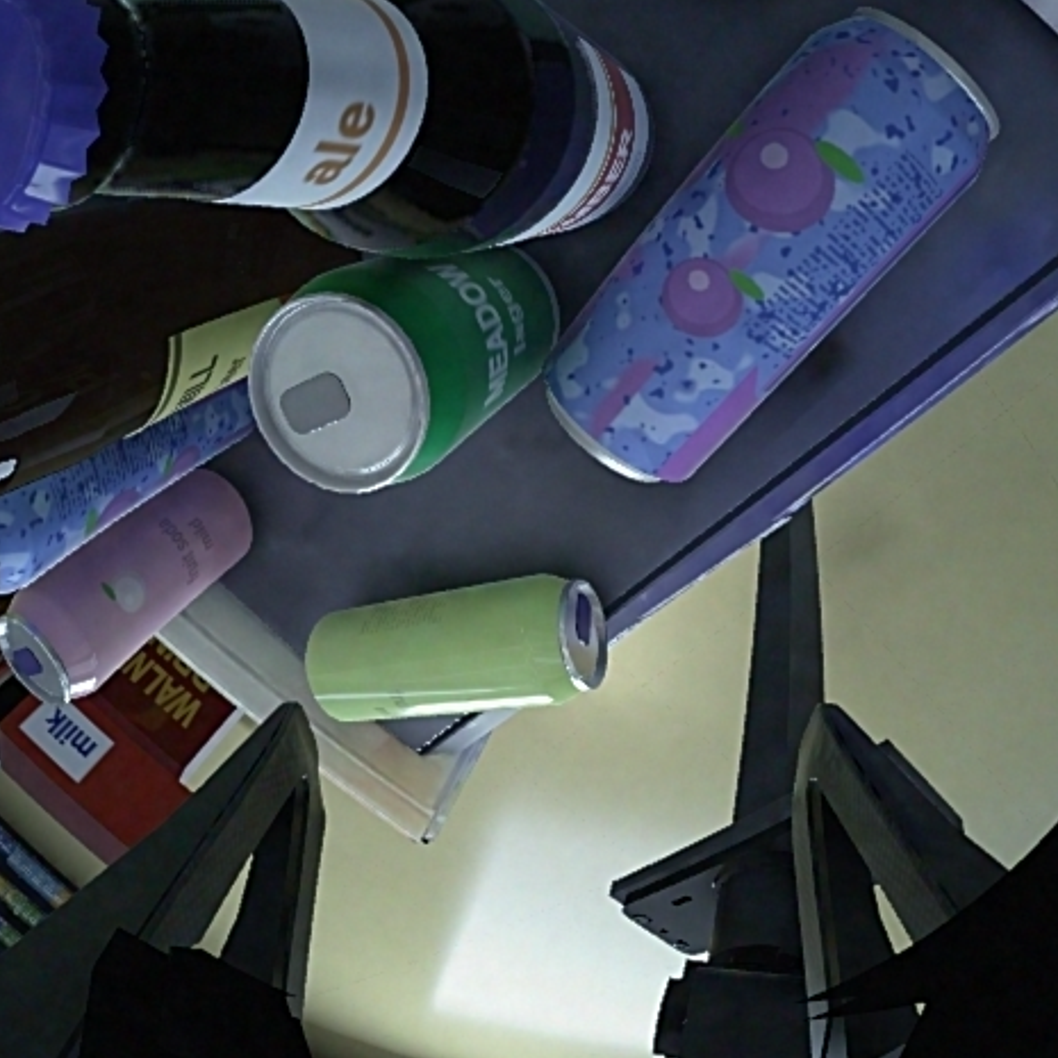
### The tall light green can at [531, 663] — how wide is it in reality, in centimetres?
5.4 centimetres

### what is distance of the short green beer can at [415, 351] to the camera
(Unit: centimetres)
16.6 centimetres

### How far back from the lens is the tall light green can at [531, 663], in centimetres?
28.9 centimetres

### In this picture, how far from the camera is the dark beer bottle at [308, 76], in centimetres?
7.1 centimetres

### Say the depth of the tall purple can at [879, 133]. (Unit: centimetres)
14.3 centimetres

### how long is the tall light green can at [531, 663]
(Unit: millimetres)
147 millimetres

